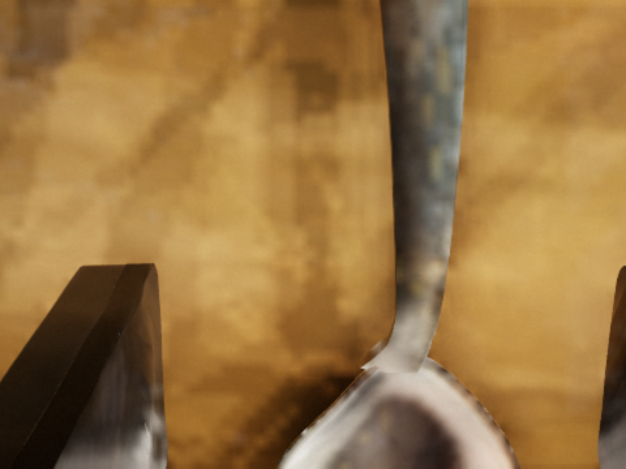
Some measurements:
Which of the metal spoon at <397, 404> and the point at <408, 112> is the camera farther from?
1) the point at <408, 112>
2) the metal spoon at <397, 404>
2
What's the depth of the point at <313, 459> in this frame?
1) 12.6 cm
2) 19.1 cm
1
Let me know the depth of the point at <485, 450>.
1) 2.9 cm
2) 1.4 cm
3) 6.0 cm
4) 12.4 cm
4
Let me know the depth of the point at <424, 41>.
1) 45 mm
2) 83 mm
2
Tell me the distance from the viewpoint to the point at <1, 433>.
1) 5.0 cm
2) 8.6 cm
1
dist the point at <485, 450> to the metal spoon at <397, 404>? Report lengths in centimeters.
1.4 cm
